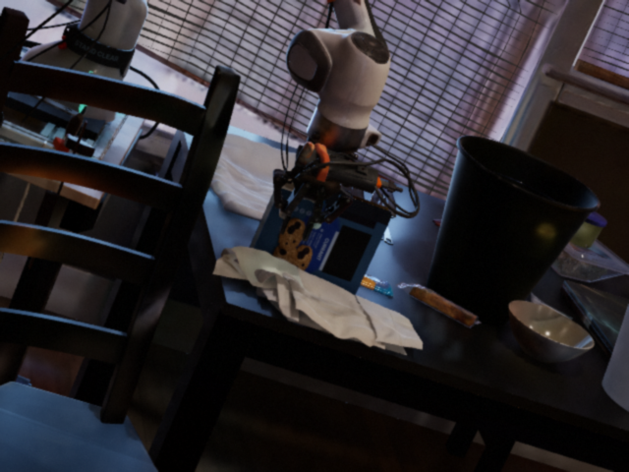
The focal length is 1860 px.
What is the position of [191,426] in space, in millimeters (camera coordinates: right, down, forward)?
(-205, 315, 3084)

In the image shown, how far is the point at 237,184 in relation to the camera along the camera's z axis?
3449 millimetres

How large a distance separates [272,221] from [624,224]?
1795mm

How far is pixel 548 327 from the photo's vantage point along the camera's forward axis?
3356mm

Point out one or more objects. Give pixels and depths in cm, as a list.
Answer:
- napkin [247,266]: 303.0 cm
- small bowl [543,323]: 335.7 cm
- black chair [55,419]: 302.1 cm
- clear plastic food container [594,271]: 381.1 cm
- white cloth [298,304]: 293.2 cm
- black trash bin [505,247]: 325.1 cm

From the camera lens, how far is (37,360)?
426.4 centimetres

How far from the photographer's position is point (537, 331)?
3.349m

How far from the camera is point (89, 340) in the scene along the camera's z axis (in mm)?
3064

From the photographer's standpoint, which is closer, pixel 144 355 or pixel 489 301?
pixel 144 355

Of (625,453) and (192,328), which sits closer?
(625,453)

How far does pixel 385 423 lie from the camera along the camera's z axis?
474.1cm

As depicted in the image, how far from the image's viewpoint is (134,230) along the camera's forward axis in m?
4.501

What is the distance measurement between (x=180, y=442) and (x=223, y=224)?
40.5 cm

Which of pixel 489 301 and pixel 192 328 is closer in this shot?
pixel 489 301

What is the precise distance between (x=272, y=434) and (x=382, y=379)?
1.336 meters

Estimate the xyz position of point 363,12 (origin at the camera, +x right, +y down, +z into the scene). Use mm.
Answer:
(79, -363, 3015)

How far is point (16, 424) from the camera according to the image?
2952mm

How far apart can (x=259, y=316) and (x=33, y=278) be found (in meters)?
0.670
